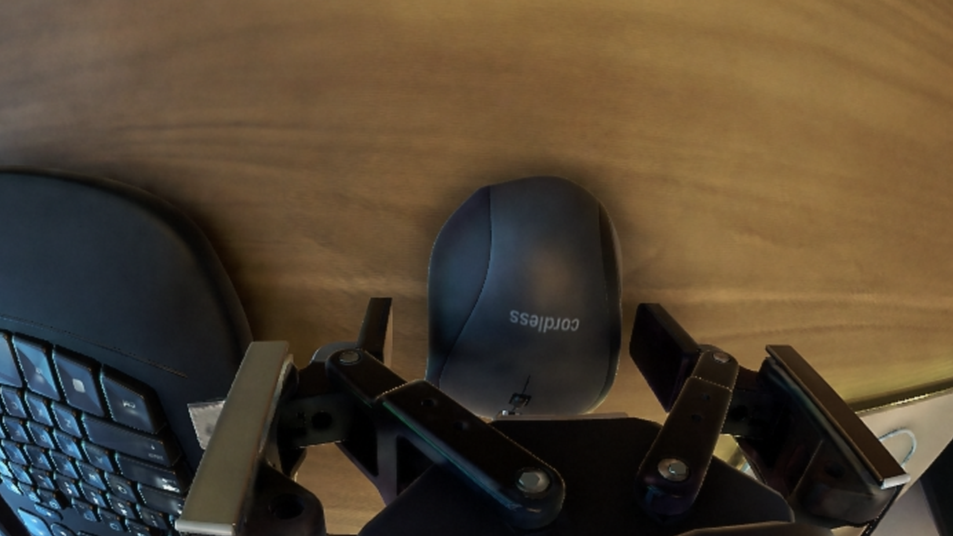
Operator check: the point at column 942, row 412 left or right of TCP?
Answer: right
Operator check: the point at column 810, row 357 left or right of TCP?
Answer: right
Operator check: the point at column 941, row 371 left or right of TCP?
Answer: right
What is the vertical displacement of the point at column 941, row 371 from the gripper axis in the gripper's frame (centimeters)? Leave out the unit. Use signs: + is down.
Answer: +7.0
How much more must the gripper move forward for its fingers to be level with the point at column 941, row 371 (centimeters)? Leave out the unit.
Answer: 1.8
How far away along the pointing direction is the point at column 810, row 357 from the gripper fingertips (centimeters)? Leave out the unit.
Answer: 1.3
I want to point straight at the point at column 942, row 412. In my camera view, up or down?
Answer: down
Relative to the claw's center line in the wrist camera, how far up or down is the point at column 810, row 357 (centimeters)? Leave out the unit. Count down as positive.
Answer: +3.7
